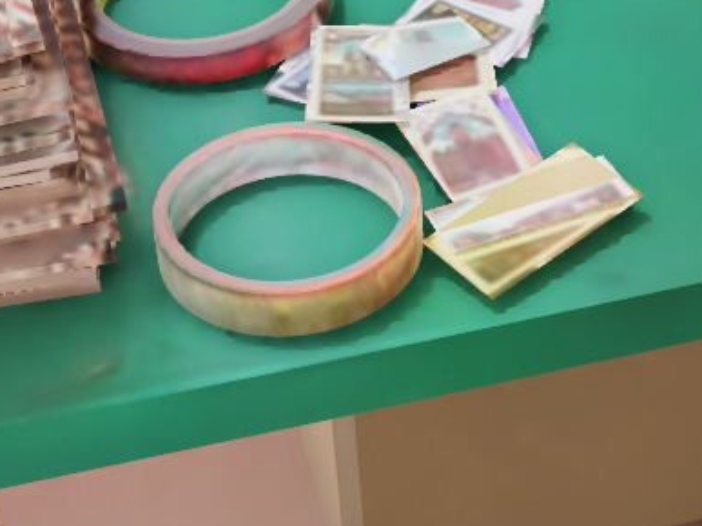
What distance separates pixel x=661, y=126 from the thin tape ring @ x=365, y=276 in cm?
=> About 13.7 cm
please estimate depth for the thin tape ring @ x=365, y=276
In cm, please.
=> About 66.4 cm
What's the range from the camera to pixel x=485, y=78 in cm?
=> About 75.2 cm
Could you estimate how far pixel x=699, y=116 is from the camera in cm?
=> About 74.3 cm
Estimate the camera's range to pixel x=421, y=477. In cm, please.
=> About 146.1 cm
is the camera less than 200 cm away from pixel x=343, y=91
=> Yep
Let me know the depth of pixel x=661, y=126. In cm, please.
=> About 74.0 cm
the depth at pixel x=405, y=91 in cm?
=> About 74.6 cm
